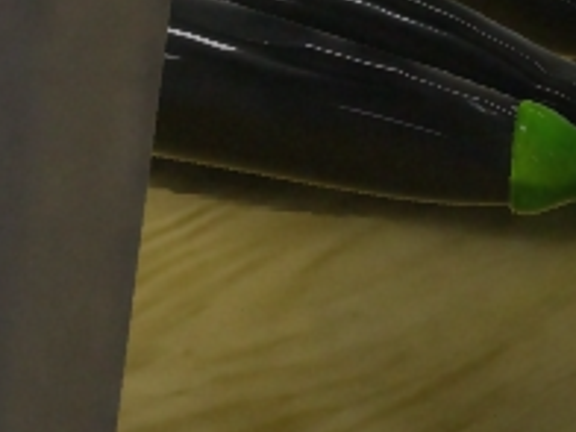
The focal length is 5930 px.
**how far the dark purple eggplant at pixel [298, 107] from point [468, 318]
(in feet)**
0.2 feet

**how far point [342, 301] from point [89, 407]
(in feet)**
2.9 feet

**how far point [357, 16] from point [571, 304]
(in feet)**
0.3 feet

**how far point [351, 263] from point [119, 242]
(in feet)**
2.9 feet

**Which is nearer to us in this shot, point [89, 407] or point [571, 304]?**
point [89, 407]

